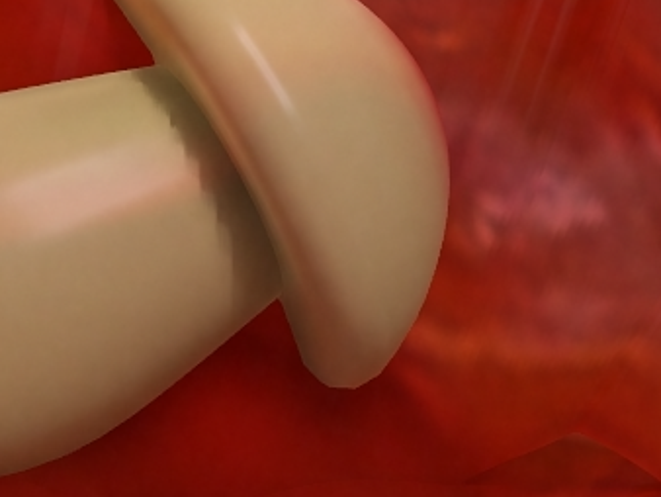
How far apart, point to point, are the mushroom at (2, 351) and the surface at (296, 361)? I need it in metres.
0.04 m

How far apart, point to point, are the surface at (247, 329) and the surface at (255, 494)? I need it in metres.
0.02 m

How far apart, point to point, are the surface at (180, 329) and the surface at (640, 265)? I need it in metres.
0.07 m

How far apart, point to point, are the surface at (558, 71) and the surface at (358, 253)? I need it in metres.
0.06 m

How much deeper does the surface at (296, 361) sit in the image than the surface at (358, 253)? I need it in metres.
0.03 m

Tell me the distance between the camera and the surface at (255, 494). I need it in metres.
0.10 m

